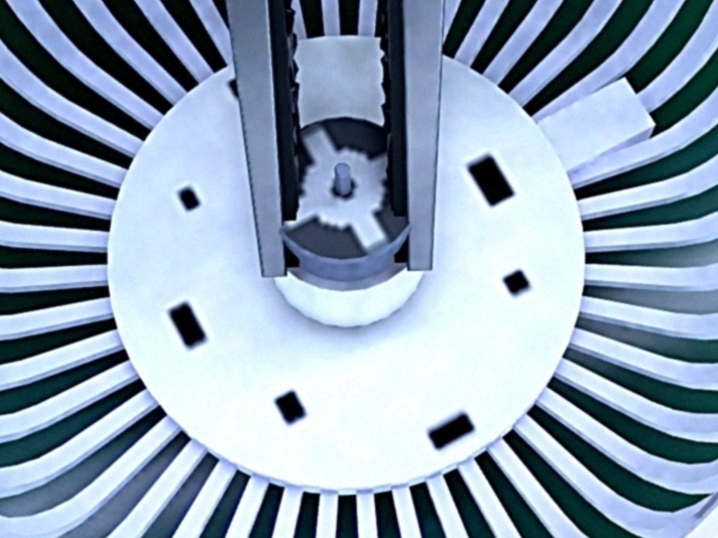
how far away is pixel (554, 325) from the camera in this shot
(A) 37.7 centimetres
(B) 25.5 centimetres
(B) 25.5 centimetres
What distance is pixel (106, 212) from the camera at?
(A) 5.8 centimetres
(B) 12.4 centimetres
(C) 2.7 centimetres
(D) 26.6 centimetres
(D) 26.6 centimetres
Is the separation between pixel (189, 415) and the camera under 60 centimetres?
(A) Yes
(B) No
(A) Yes
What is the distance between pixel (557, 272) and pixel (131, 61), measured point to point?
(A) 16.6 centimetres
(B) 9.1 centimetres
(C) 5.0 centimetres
(B) 9.1 centimetres
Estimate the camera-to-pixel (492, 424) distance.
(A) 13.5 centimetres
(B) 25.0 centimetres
(B) 25.0 centimetres
